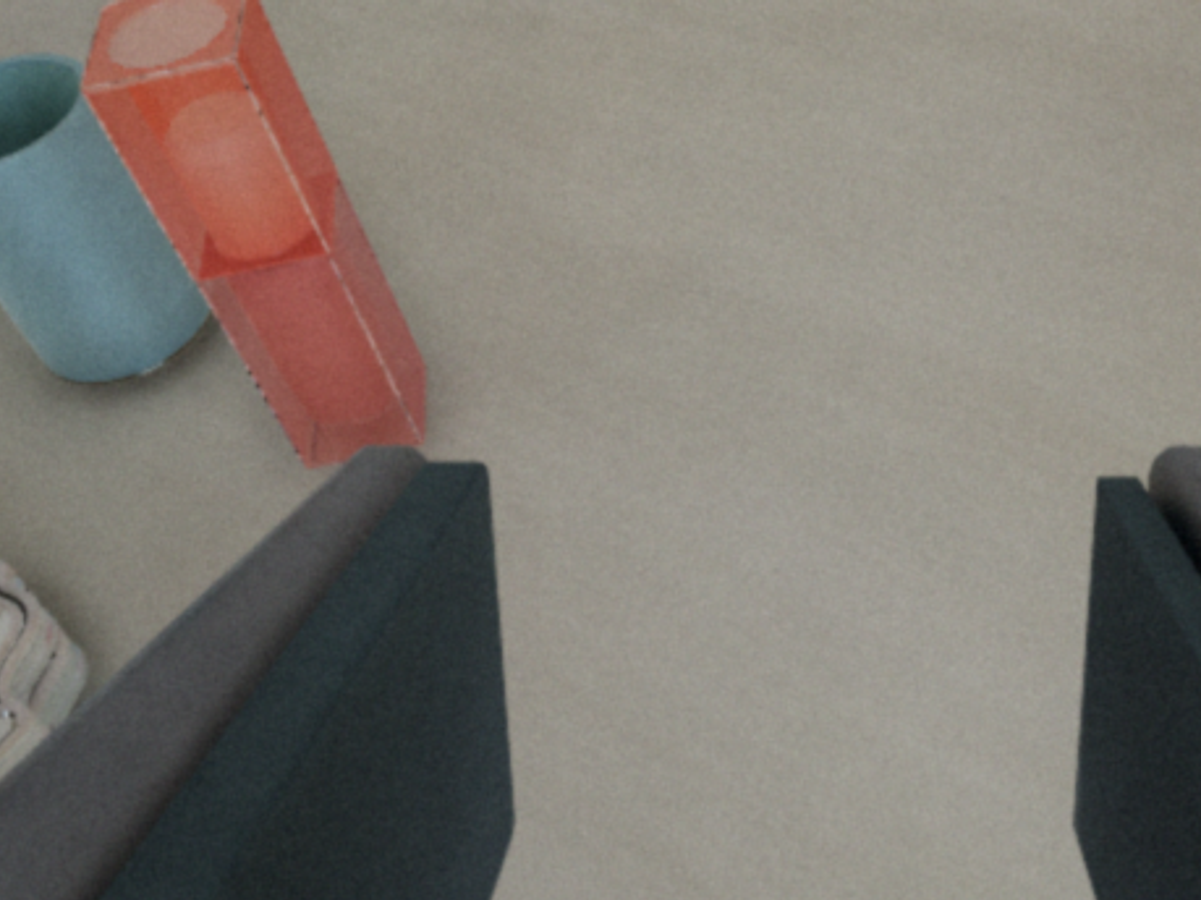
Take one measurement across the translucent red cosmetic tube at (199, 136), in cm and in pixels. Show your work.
Actual size ≈ 2.7 cm
Endpoints: (127, 169), (300, 90)
Size in pixels = √((300 − 127)² + (169 − 90)²) = 190 px
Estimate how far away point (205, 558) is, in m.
0.23
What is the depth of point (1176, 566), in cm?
6.3
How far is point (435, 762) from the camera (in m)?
0.06
